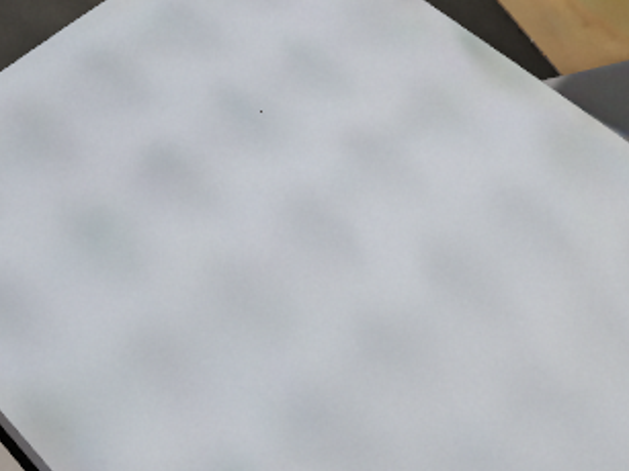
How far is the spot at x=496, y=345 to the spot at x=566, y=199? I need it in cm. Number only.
6.9
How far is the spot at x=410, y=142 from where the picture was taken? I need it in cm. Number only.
47.1
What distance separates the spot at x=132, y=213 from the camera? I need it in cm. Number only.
43.1
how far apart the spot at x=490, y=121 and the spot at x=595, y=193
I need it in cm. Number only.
4.4
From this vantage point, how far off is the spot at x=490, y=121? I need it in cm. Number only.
48.3
